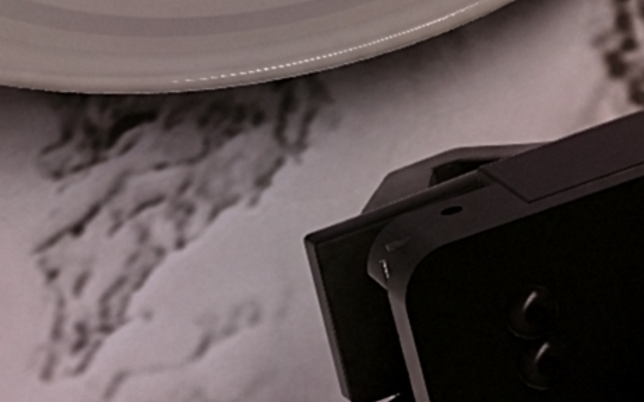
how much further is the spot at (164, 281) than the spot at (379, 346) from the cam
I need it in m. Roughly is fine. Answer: 0.13 m
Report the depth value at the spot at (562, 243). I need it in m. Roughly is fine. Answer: 0.39 m
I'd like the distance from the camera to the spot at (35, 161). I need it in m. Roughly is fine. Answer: 0.57 m
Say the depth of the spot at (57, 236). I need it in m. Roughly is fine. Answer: 0.56 m
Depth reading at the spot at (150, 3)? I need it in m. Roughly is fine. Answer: 0.58 m
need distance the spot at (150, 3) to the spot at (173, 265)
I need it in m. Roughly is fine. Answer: 0.05 m
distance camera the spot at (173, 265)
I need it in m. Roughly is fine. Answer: 0.55 m
